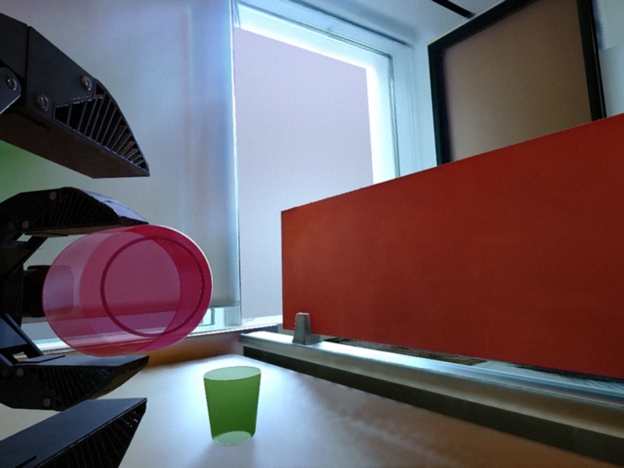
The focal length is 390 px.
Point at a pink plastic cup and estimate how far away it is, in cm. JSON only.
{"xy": [141, 310], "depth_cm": 17.1}
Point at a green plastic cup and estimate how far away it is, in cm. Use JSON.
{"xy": [237, 387], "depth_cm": 49.7}
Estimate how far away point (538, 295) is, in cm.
53.2
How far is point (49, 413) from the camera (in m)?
0.659
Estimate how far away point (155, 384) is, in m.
0.817
